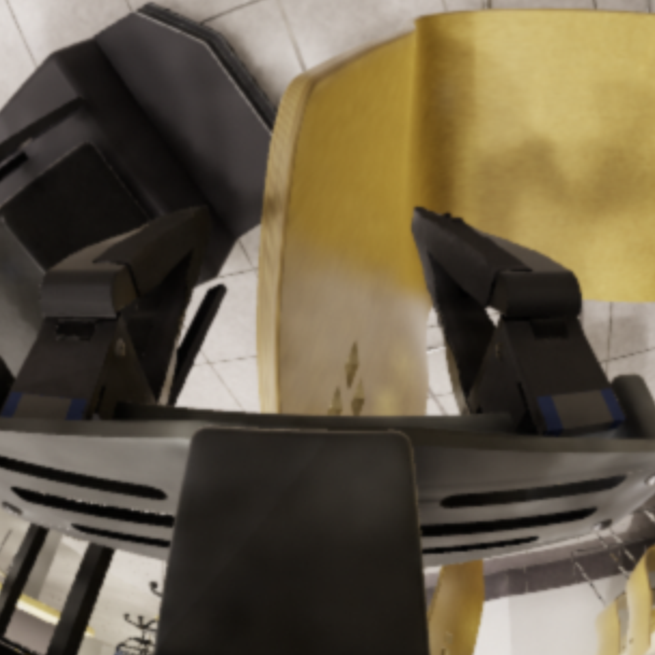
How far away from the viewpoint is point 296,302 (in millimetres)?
186

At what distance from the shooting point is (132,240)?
0.107 meters

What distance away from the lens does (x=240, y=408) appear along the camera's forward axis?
64.70 inches

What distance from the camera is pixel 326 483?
0.167ft

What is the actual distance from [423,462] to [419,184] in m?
0.473

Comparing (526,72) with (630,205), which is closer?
(526,72)

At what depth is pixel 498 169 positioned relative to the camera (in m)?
0.519

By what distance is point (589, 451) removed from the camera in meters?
0.065

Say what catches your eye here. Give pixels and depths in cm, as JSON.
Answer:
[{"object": "wooden chair", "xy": [574, 141], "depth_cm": 46.9}]

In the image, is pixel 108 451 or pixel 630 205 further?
pixel 630 205

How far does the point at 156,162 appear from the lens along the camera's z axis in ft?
2.872

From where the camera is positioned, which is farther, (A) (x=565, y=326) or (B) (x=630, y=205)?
(B) (x=630, y=205)

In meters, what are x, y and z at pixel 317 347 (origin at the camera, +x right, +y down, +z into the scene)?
(-0.005, 0.010, 0.232)

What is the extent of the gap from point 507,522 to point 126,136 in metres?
0.922

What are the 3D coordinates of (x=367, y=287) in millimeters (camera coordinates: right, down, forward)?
(26, -26, 318)

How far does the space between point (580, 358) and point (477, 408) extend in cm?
3.1

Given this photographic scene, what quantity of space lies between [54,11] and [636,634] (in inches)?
98.12

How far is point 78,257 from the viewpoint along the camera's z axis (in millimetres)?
98
